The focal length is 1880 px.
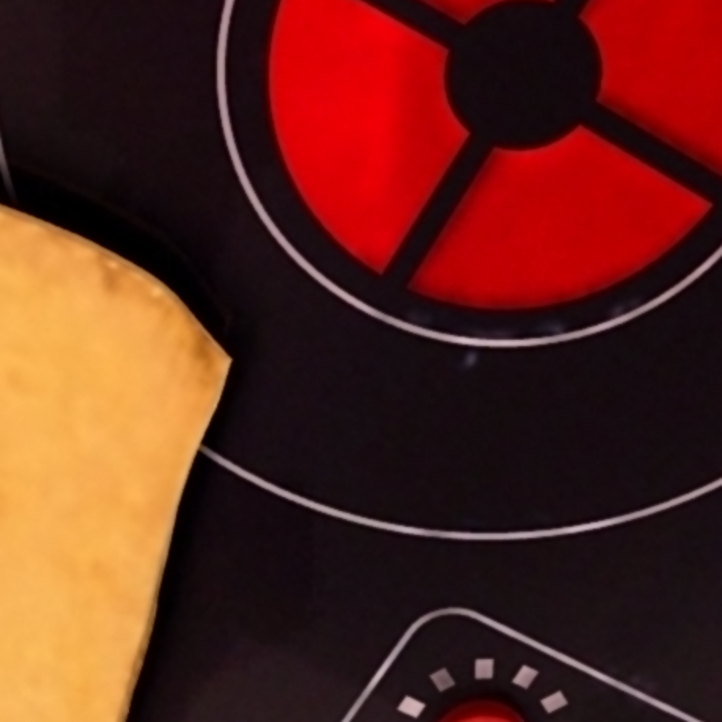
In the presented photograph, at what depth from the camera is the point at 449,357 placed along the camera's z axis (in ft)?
0.666

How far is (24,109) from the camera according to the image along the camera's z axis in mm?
190

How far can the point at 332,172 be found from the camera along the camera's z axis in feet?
0.636

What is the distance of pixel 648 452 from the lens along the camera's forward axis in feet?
0.686

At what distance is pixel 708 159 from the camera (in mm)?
195

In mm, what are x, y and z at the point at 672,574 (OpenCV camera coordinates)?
(36, 25, 216)

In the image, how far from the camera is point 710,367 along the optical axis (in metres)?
0.205

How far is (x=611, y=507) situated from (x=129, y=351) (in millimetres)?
58

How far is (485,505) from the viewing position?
211 millimetres

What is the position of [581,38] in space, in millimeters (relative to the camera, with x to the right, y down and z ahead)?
(22, -33, 190)

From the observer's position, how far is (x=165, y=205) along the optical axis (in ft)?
0.638

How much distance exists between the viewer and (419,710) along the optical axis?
22.1 cm

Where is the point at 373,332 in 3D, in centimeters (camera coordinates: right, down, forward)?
(0.1, -0.3, 20.1)
